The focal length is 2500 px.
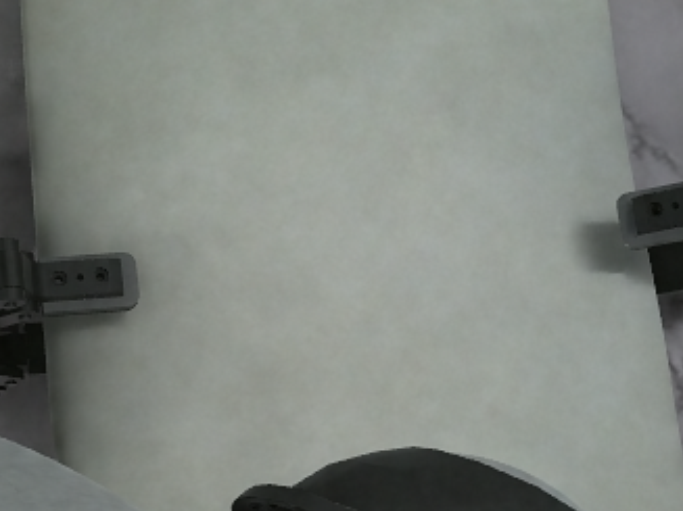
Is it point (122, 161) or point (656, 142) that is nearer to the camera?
point (122, 161)

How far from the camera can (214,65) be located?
39.62 inches

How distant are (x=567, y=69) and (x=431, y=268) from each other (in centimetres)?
11.2

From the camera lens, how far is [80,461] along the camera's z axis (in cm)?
97.7

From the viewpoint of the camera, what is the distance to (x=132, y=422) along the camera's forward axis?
967 millimetres

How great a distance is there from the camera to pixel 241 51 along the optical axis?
1.009 meters

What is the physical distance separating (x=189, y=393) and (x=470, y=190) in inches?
5.54

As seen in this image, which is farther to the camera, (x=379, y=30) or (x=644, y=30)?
(x=644, y=30)

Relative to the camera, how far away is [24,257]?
0.942m

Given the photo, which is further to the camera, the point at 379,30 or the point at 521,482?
the point at 379,30

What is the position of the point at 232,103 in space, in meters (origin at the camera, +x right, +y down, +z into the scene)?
(-0.044, -0.061, 1.000)

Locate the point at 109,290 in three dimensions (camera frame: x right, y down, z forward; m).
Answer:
(-0.089, 0.014, 0.956)

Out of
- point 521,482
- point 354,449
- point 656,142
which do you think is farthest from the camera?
point 656,142

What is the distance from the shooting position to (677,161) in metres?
1.107

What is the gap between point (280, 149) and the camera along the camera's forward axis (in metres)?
0.992

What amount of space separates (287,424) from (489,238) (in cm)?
11.4

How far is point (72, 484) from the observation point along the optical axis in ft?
2.157

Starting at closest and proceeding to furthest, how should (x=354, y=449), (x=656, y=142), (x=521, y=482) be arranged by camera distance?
(x=521, y=482)
(x=354, y=449)
(x=656, y=142)

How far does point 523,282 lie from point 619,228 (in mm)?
55

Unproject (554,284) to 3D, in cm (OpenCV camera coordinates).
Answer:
(8.5, 1.2, 99.7)

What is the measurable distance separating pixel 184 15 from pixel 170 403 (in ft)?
0.535

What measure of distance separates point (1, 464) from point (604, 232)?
41.1 cm

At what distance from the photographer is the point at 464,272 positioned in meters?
0.992
